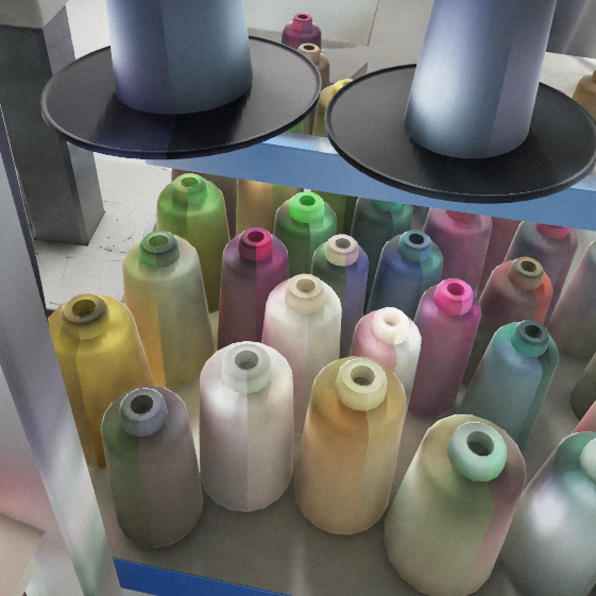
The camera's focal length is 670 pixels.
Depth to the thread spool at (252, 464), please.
about 17.2 in
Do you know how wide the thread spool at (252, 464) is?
about 2.5 in
